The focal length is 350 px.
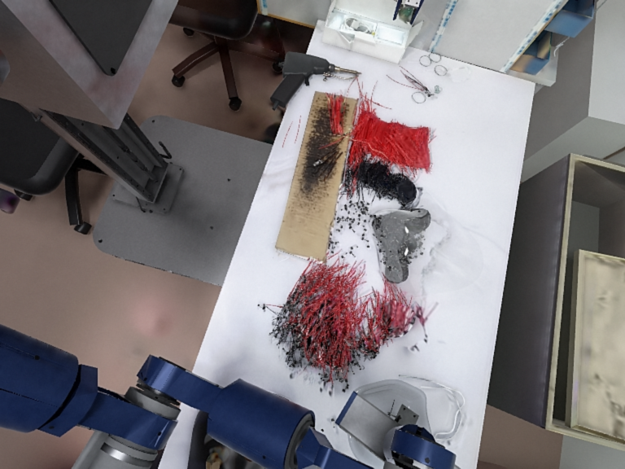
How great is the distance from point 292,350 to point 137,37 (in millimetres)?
572

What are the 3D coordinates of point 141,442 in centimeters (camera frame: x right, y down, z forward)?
(-17.1, 20.8, 34.7)

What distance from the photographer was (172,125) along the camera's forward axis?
122.6cm

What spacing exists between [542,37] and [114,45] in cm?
104.7

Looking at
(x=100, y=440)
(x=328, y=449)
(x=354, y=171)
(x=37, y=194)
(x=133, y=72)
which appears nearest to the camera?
(x=328, y=449)

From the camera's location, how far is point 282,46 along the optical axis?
175.6cm

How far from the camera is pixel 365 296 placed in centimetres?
74.3

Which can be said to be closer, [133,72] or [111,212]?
[133,72]

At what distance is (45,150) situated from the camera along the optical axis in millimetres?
1096

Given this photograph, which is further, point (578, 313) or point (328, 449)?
point (578, 313)

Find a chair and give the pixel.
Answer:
(236, 18)

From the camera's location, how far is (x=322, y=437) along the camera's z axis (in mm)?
325

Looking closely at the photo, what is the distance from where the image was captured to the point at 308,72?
2.783 ft

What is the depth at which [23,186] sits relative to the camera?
3.518 ft

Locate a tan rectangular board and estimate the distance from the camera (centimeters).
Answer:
(322, 197), 78.9 centimeters

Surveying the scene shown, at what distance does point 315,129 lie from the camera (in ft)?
2.729

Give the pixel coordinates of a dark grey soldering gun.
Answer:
(290, 85)

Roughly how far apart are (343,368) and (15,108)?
1.299 metres

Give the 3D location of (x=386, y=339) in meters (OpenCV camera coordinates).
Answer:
(0.152, 0.215, 0.711)

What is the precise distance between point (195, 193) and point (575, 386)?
1176 mm
